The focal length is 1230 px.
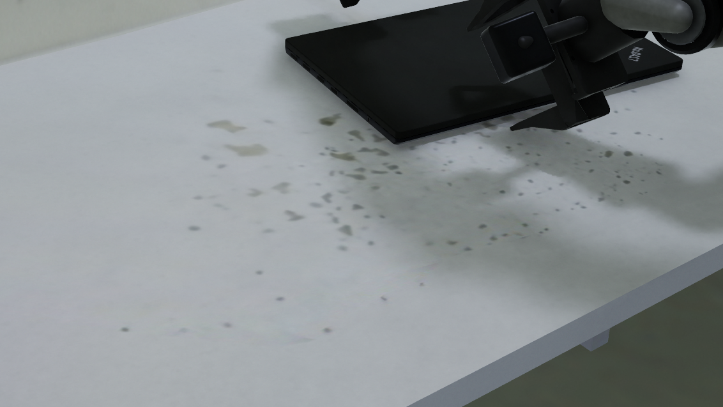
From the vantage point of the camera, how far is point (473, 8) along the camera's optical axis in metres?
1.235

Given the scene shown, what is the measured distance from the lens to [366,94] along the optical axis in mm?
1070

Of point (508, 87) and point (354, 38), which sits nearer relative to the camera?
point (508, 87)

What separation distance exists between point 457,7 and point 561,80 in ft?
0.976

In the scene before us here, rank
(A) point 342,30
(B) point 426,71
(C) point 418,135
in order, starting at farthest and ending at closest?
(A) point 342,30 > (B) point 426,71 > (C) point 418,135

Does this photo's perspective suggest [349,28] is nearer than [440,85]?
No

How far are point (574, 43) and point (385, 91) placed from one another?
19.1 cm

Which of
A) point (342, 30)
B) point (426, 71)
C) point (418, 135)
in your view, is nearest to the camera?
point (418, 135)

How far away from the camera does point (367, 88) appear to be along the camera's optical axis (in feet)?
3.540

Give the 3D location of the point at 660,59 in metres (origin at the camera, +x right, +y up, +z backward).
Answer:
(0.277, 0.133, -1.140)

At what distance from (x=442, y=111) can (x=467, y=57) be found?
0.112 metres

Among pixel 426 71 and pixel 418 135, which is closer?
pixel 418 135

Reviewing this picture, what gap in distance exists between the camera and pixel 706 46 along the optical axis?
882 mm

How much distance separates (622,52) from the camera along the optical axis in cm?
115.3

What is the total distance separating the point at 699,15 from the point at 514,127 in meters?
0.207

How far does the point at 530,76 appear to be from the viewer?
3.627ft

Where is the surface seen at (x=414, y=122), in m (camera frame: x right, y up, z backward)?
(0.044, 0.067, -1.026)

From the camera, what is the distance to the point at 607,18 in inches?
36.42

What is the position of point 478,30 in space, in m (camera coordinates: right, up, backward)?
(0.113, 0.166, -1.189)

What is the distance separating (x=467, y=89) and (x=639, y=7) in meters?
0.221

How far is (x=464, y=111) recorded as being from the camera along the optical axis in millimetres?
1045

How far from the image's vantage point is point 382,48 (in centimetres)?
115.0

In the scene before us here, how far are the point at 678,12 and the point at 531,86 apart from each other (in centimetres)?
23.3
